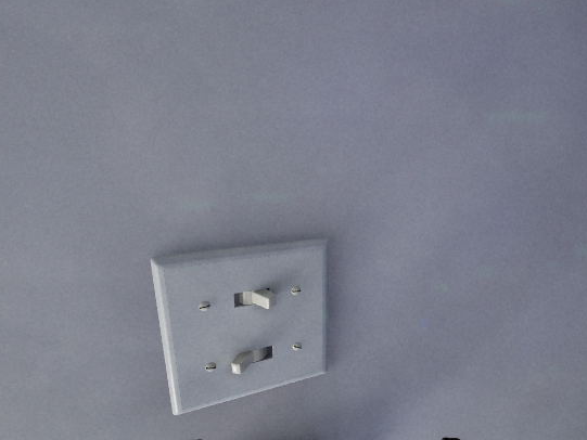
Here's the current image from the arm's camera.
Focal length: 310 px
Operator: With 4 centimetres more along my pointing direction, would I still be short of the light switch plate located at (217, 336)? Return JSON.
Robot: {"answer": true}
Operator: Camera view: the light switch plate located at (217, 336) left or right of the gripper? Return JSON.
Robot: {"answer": "left"}
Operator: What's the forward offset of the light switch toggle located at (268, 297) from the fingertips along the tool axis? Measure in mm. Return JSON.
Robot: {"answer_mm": 86}
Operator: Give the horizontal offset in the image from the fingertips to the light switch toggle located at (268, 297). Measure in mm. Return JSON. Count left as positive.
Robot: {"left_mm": 40}
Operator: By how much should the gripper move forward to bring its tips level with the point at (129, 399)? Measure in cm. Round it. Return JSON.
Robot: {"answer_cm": 7}
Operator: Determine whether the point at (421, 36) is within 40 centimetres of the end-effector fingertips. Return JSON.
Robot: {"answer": true}
